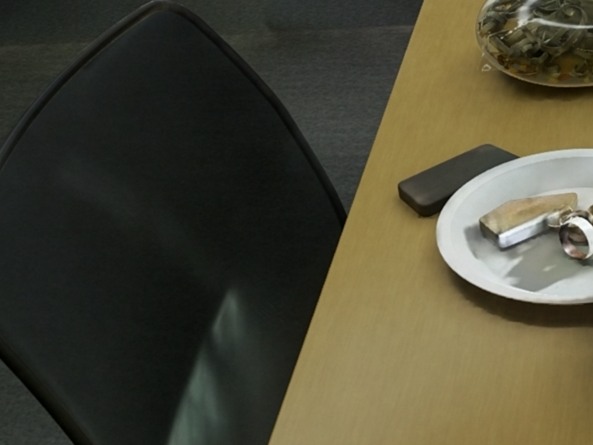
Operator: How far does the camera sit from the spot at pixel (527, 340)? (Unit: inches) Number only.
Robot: 42.0
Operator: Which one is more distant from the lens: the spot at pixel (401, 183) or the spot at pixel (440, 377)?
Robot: spot at pixel (401, 183)
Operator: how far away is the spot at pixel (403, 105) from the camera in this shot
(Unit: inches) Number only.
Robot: 55.8
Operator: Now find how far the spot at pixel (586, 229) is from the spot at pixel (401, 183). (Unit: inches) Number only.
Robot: 8.0
